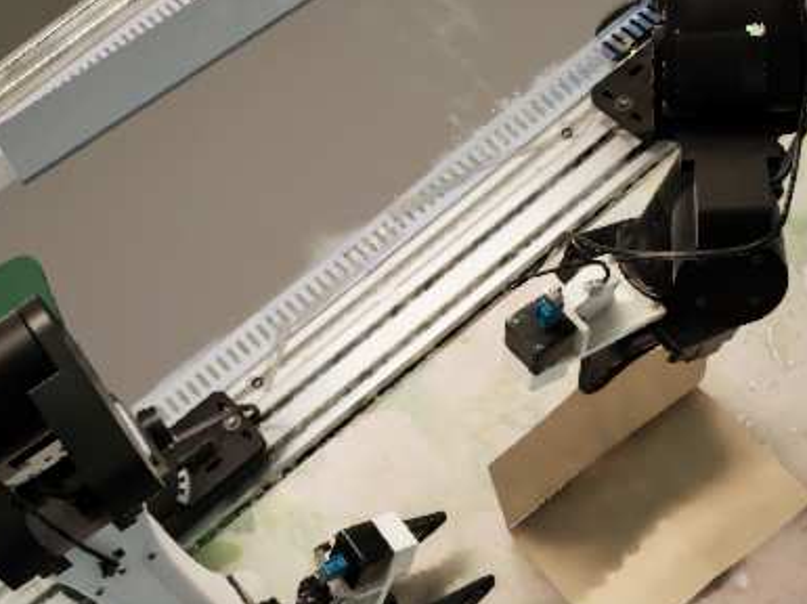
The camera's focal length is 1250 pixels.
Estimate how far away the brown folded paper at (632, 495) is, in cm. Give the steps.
Real size ≈ 18.8 cm
Edge pixels: (541, 570), (731, 415)
Apparent size = √((731 − 541)² + (570 − 415)²) = 245 px
Distance from the camera = focal length × real size / apparent size = 1250 × 18.8 / 245 = 95.9 cm
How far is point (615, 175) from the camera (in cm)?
108.2
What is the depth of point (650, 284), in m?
0.731
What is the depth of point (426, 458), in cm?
100.2
